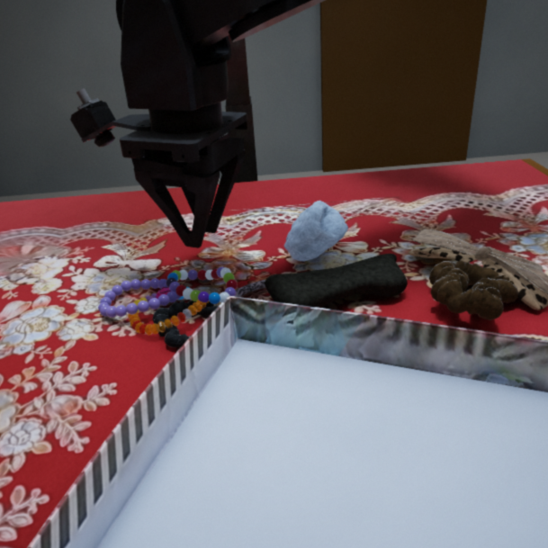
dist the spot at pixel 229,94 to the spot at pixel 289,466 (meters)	0.71
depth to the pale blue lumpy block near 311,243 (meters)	0.46
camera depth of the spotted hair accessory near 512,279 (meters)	0.41
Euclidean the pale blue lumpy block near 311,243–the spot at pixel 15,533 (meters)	0.31
